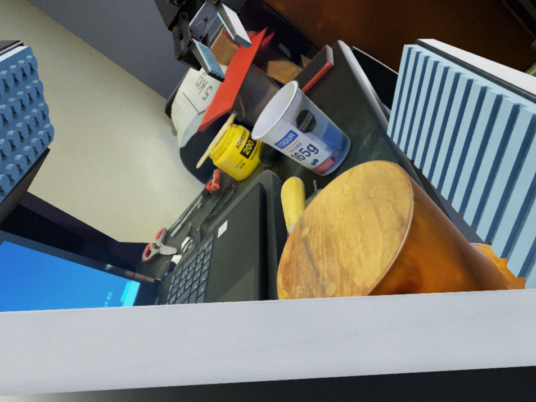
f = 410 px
In the image, to point at the surface at 452,226, up or down for the end effector?
down
In the image, to point at the surface at 374,169, up or down for the end effector?
down
In the image, to point at the surface at 230,224, up or down for the end effector?
down
i need the depth for the surface at 452,226
(Unit: cm)
about 18.9 centimetres
